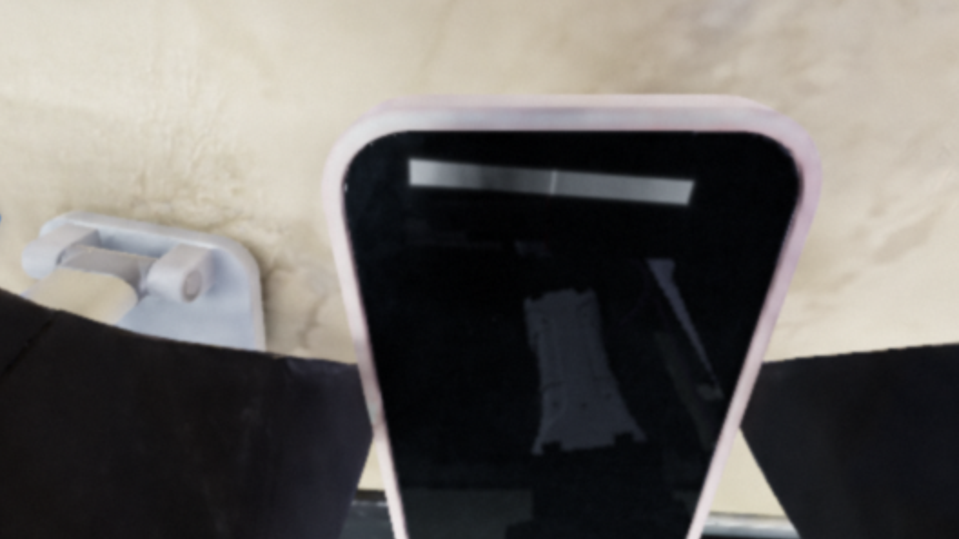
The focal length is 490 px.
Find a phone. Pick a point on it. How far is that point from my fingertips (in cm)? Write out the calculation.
Where the fingertips would meet: at (556, 346), depth ≈ 10.1 cm
Phone: at (618, 322), depth ≈ 8.6 cm
Ahead = object depth − fingertip depth = 8.6 − 10.1 = -1.5 cm
Right of the fingertips ≈ 1.0 cm
Down from the fingertips ≈ -0.6 cm
Total distance = √(ahead² + right² + down²) = √((-1.5)² + 1.0² + (-0.6)²) = 1.9 cm
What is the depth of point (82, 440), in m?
0.035
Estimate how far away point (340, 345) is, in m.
0.187
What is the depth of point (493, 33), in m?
0.132
